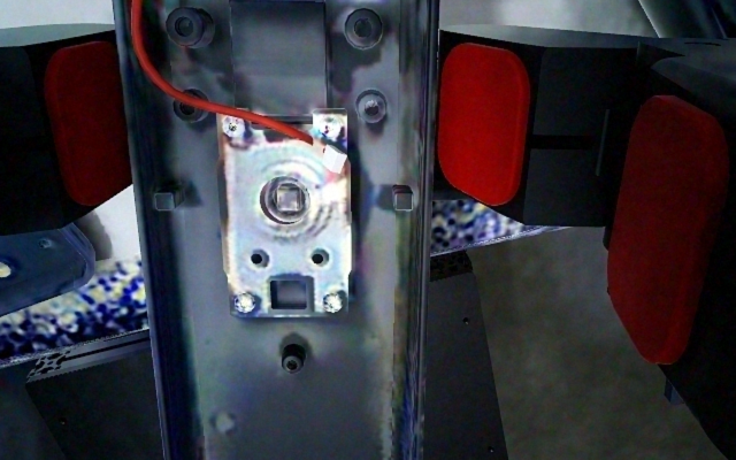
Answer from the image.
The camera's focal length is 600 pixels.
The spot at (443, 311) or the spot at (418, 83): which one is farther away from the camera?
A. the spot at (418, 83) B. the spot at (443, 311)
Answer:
B
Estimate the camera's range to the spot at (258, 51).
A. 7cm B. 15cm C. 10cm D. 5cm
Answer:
B
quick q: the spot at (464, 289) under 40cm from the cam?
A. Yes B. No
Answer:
B
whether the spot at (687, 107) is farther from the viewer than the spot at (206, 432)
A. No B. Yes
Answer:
A
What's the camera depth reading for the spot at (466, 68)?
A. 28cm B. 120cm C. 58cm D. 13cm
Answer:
D
